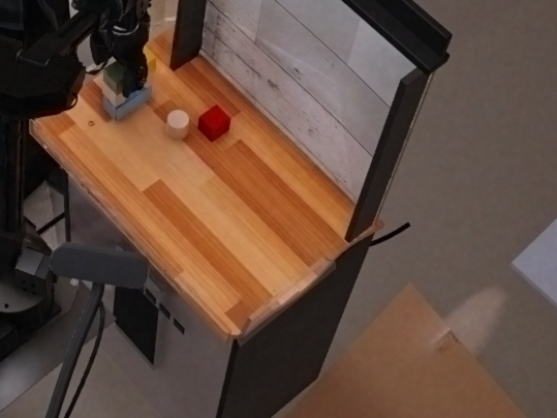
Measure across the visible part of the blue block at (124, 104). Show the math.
True span ~ 6.1 cm
Edge pixels: (104, 109), (148, 99)
Span in the image = sqrt((148 - 104)**2 + (109 - 99)**2) = 45 px
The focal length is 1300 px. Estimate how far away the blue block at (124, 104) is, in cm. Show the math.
Depth = focal length * true span / span in the image = 1300 * 6.1 / 45 = 176.2 cm
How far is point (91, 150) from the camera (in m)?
1.677
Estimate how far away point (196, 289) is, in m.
1.578
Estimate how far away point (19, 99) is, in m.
1.235
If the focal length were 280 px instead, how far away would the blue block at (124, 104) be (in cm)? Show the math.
Depth = focal length * true span / span in the image = 280 * 6.1 / 45 = 38.0 cm
